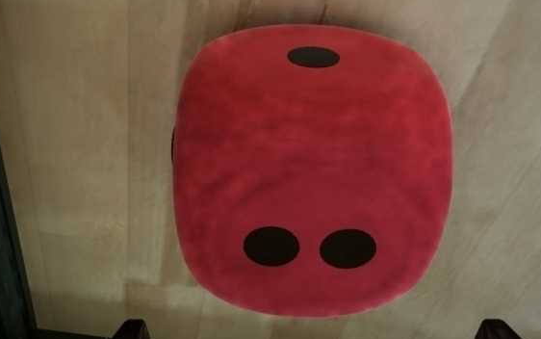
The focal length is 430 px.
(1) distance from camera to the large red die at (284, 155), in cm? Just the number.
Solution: 10.6
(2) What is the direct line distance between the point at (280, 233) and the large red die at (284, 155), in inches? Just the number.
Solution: 1.0
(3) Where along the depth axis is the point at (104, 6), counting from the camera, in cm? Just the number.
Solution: 16.5
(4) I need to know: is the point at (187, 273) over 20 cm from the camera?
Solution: yes
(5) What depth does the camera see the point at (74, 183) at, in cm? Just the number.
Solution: 21.7
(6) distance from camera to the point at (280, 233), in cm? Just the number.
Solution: 12.1
